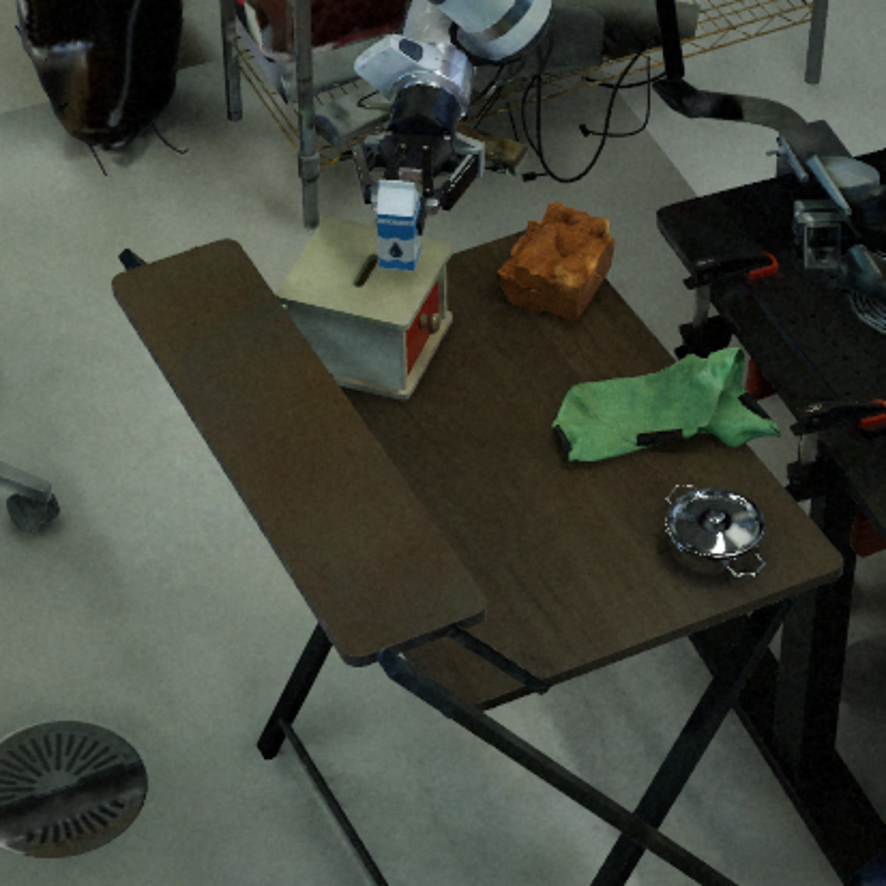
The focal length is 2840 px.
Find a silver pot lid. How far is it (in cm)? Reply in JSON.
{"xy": [732, 515], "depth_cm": 287.8}
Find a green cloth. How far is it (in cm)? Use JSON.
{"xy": [618, 404], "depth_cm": 304.7}
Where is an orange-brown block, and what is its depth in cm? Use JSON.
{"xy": [533, 277], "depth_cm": 314.7}
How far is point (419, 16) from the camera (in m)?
3.14
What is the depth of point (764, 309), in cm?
314.2
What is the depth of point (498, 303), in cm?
319.1
